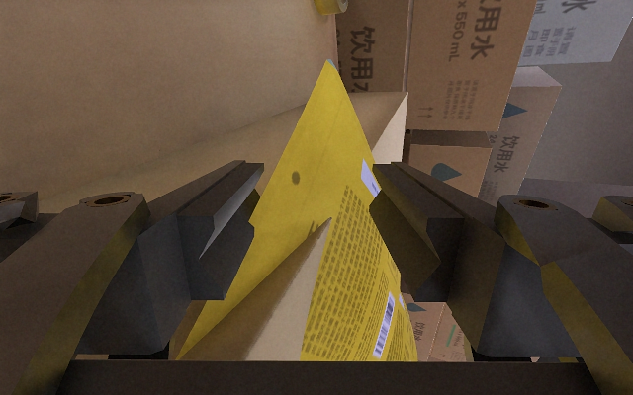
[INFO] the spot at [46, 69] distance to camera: 16.0 centimetres.
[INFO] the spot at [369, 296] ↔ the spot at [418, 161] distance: 73.8 centimetres.
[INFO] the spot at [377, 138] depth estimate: 25.5 centimetres.
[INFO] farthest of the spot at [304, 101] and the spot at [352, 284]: The spot at [304, 101].
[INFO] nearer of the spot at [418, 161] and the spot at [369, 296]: The spot at [369, 296].
